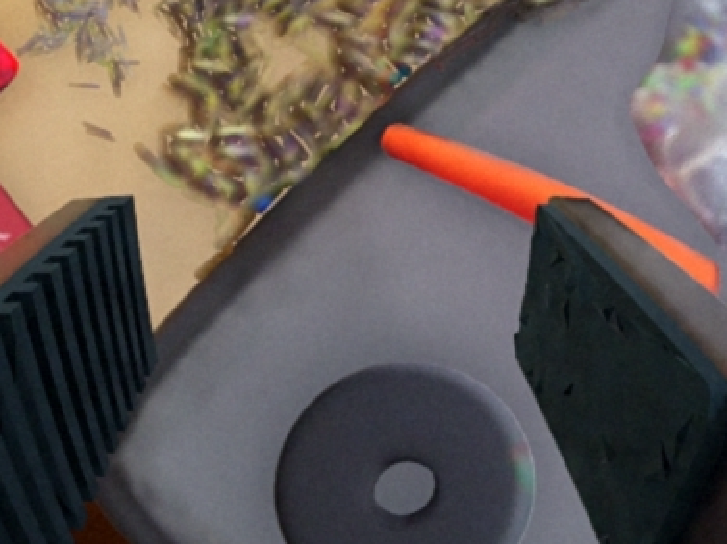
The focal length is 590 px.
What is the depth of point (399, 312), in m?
0.151
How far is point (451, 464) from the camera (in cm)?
13.5
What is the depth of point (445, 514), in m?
0.134
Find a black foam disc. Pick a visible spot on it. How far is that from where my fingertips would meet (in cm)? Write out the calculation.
Where the fingertips would meet: pixel (329, 281), depth ≈ 7.5 cm
Black foam disc: pixel (379, 412), depth ≈ 13.5 cm
Ahead = object depth - fingertip depth = 13.5 - 7.5 = 6.0 cm
Right of the fingertips ≈ 0.9 cm
Down from the fingertips ≈ 2.6 cm
Distance = √(ahead² + right² + down²) = √(6.0² + 0.9² + 2.6²) = 6.6 cm
